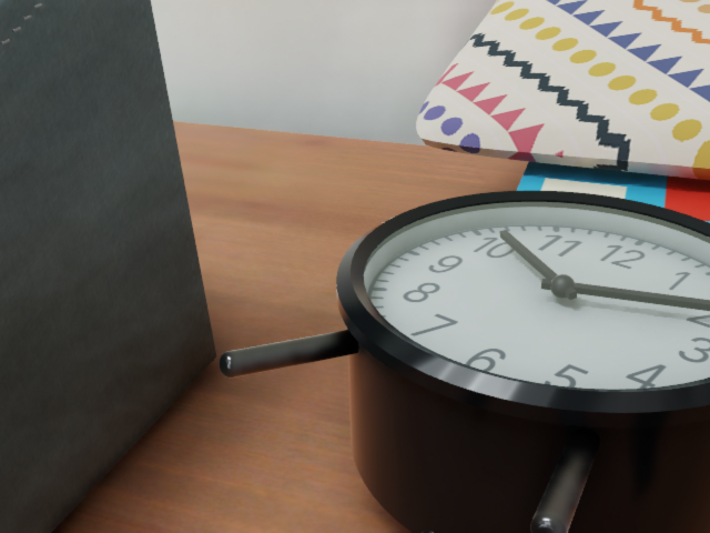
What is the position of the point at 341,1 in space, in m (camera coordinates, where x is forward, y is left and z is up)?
(0.395, 0.006, 0.120)

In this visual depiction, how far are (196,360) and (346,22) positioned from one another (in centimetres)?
21.4

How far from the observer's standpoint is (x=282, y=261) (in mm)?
297

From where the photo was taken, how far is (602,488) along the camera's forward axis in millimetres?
151

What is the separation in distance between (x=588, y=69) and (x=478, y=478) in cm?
16.2

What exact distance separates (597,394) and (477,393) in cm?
1.9

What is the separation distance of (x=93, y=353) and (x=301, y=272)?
10.2cm

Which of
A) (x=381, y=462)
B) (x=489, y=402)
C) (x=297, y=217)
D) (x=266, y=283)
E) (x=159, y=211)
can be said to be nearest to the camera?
(x=489, y=402)

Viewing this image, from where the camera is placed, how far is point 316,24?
0.406m

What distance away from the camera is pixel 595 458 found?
14.9 centimetres

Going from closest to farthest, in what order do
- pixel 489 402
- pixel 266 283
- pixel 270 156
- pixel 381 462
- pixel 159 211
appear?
pixel 489 402 → pixel 381 462 → pixel 159 211 → pixel 266 283 → pixel 270 156

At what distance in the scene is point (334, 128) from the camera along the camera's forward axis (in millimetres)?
429

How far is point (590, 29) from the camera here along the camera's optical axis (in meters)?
0.283

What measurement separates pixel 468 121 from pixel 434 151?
90 mm

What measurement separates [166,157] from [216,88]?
0.242m

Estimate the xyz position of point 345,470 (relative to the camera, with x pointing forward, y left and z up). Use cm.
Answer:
(20.9, 0.2, -4.9)

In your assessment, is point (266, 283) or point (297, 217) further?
point (297, 217)

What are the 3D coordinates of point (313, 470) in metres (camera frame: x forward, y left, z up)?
(0.209, 0.010, -0.049)

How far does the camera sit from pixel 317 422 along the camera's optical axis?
0.224 metres

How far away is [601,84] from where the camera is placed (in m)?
0.271

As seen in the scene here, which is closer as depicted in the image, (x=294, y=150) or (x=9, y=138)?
(x=9, y=138)

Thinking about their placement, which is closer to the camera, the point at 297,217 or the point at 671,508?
the point at 671,508

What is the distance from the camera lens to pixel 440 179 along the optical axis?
1.132ft
